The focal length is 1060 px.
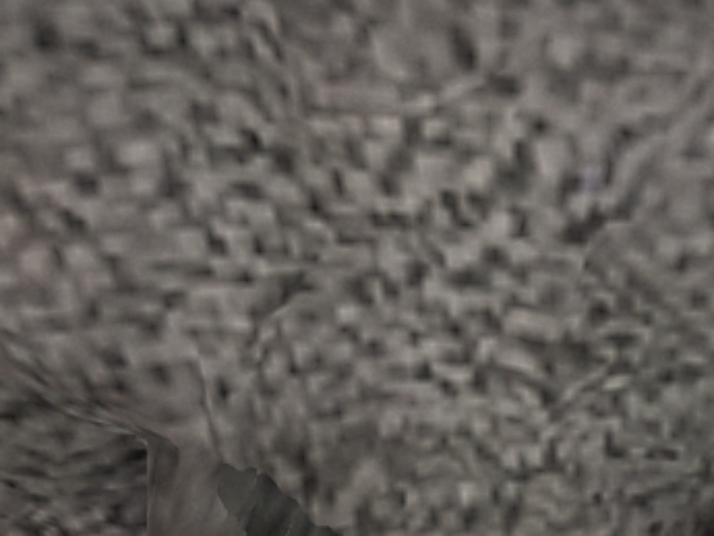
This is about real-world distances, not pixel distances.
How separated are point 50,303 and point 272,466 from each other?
0.018 meters

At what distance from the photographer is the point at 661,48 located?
0.064 meters

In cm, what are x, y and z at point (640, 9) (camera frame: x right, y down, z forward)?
(1.7, -1.5, 6.3)

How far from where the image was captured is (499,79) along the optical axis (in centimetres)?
6.6

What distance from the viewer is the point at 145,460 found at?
0.272 ft

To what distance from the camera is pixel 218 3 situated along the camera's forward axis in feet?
0.219

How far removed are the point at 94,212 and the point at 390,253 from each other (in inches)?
0.76

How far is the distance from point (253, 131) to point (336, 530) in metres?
0.029

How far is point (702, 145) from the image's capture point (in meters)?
0.067

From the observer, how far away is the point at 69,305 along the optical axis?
0.073 meters

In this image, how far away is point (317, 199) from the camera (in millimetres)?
72

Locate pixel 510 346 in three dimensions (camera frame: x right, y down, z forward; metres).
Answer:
(0.011, 0.006, 0.075)

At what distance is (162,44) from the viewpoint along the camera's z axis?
68 mm

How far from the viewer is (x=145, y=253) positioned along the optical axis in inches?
2.85

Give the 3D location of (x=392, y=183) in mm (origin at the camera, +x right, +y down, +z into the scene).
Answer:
(2, -6, 71)
